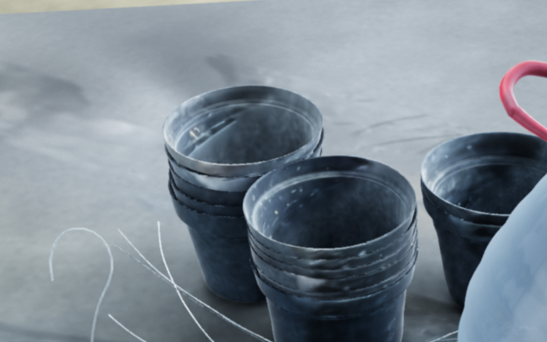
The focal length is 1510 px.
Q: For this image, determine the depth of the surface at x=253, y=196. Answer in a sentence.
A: The distance between the lens and the surface at x=253, y=196 is 133 centimetres.
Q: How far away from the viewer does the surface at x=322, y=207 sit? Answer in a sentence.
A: The range from the camera to the surface at x=322, y=207 is 137 centimetres.
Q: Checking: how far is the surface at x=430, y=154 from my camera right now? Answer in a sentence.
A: The distance from the camera to the surface at x=430, y=154 comes out to 140 centimetres.
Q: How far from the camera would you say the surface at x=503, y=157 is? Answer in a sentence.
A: The surface at x=503, y=157 appears at a camera distance of 144 centimetres.
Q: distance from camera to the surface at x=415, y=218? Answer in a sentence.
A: In camera coordinates, the surface at x=415, y=218 has a depth of 128 centimetres.
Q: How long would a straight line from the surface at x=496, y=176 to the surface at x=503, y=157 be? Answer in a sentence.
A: As the crow flies, the surface at x=496, y=176 to the surface at x=503, y=157 is 2 centimetres.
